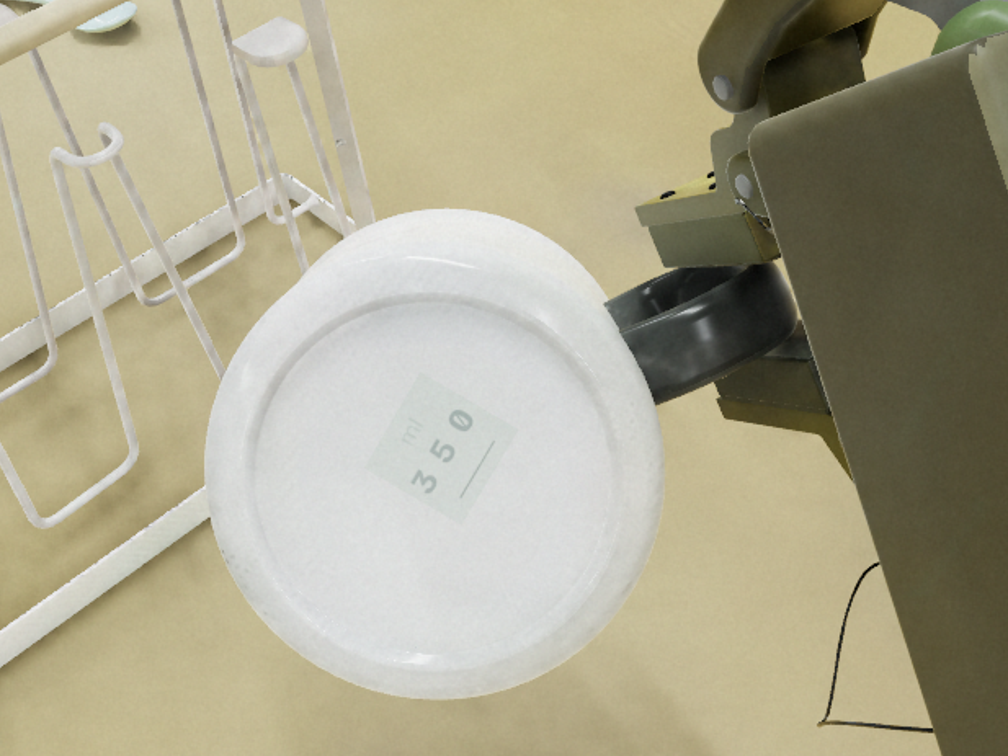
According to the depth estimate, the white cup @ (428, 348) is 235 mm from the camera.
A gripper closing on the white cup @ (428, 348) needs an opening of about 82 mm.
